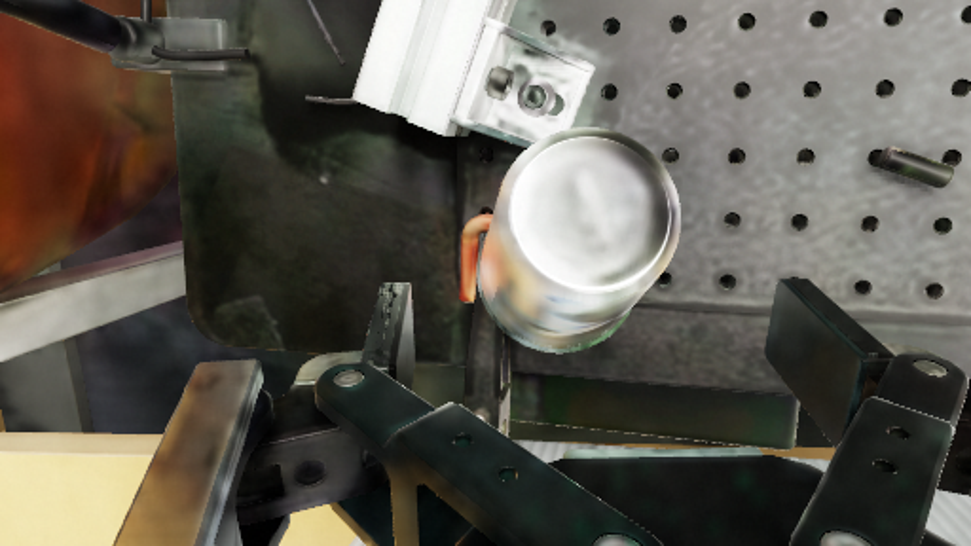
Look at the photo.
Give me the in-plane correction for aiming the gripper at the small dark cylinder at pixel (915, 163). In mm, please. 133 right; 11 up
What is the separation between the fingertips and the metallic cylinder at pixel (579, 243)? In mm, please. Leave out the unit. 18
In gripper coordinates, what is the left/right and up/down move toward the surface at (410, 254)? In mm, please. 58 left; 47 down
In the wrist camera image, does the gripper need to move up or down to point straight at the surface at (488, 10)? up
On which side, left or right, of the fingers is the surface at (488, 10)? left
